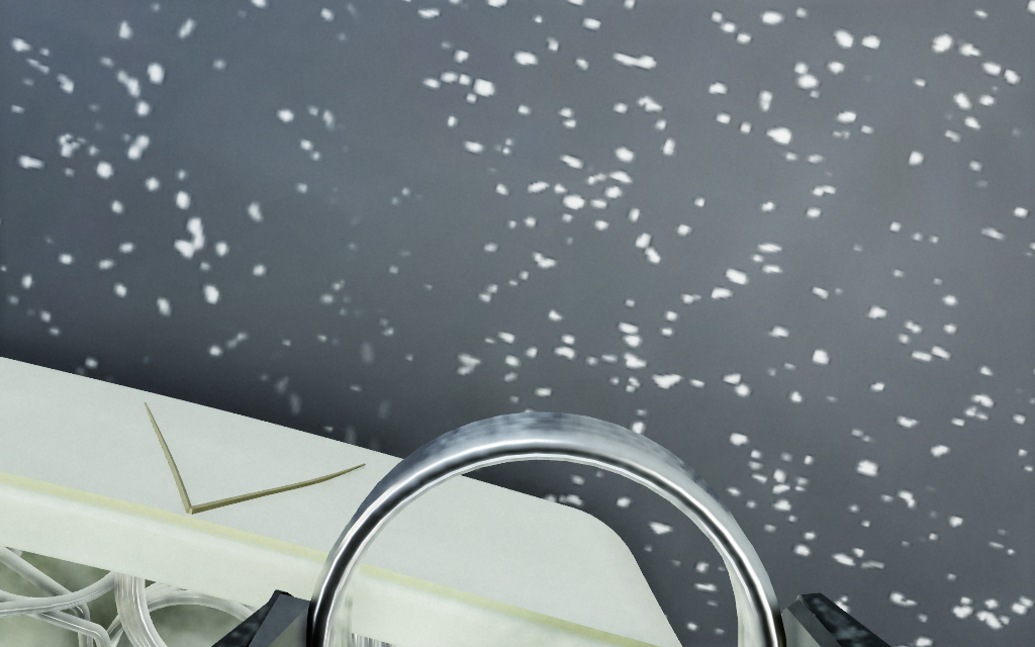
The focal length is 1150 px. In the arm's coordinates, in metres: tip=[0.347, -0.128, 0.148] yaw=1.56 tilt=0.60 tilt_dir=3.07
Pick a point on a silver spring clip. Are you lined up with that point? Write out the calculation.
Silver spring clip: pixel (48, 606)
Going straight down, the gripper lands at: (517, 320)
Offset right in the image: about -0.124 m
Offset up in the image: about -0.065 m
Image right, in the arm's axes = (cos(yaw), sin(yaw)) = (cos(1.56), sin(1.56)) = (0.011, 1.000)
Image up, in the arm's axes = (-sin(yaw), cos(yaw)) = (-1.000, 0.011)
Move = offset right * image right + offset up * image up = -0.124 * (0.011, 1.000) + (-0.065) * (-1.000, 0.011) = (0.064, -0.125) m
New position = tip + move = (0.347, -0.128) + (0.064, -0.125) = (0.411, -0.253) m
Length of the move = sqrt(0.064^2 + (-0.125)^2) = 0.140 m
Lined up (within 0.02 m)? 0.140 >= 0.02, so no
